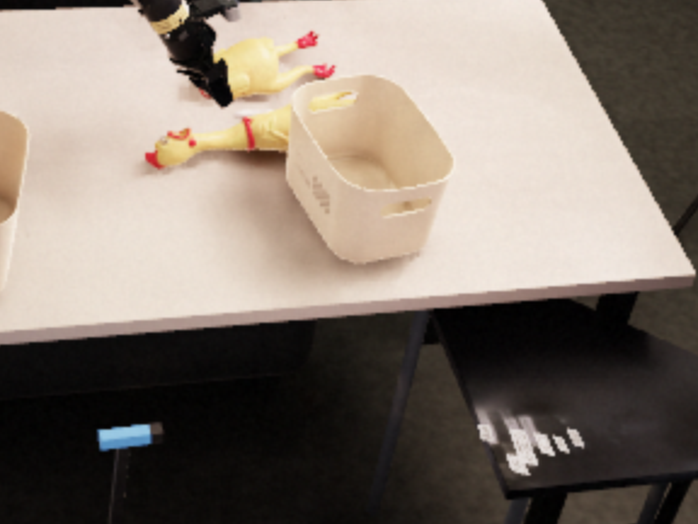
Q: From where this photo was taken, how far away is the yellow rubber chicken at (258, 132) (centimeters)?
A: 281 cm
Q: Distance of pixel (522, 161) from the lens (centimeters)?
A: 294 cm
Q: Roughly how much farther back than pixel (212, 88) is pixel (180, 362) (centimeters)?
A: 67 cm
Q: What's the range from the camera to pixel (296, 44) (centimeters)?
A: 302 cm
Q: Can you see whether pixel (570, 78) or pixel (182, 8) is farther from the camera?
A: pixel (570, 78)
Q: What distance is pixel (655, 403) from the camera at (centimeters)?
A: 280 cm
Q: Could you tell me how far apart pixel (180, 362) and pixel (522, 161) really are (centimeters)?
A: 78 cm
